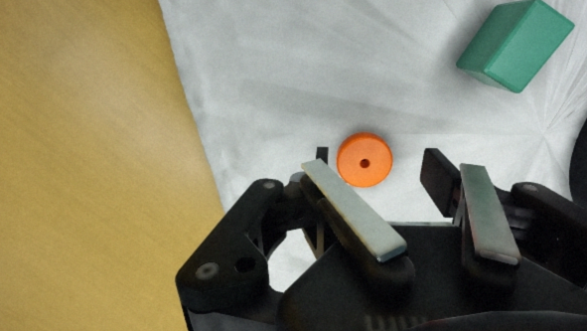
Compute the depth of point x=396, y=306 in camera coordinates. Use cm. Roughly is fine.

7 cm, roughly.

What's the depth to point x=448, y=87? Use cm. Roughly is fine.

16 cm.

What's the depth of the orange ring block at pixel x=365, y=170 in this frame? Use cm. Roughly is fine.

The orange ring block at pixel x=365, y=170 sits about 18 cm away.

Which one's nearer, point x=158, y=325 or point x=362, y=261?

Closer: point x=362, y=261

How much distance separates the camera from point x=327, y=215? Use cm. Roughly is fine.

Somewhere near 9 cm.

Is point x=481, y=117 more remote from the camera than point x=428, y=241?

Yep.

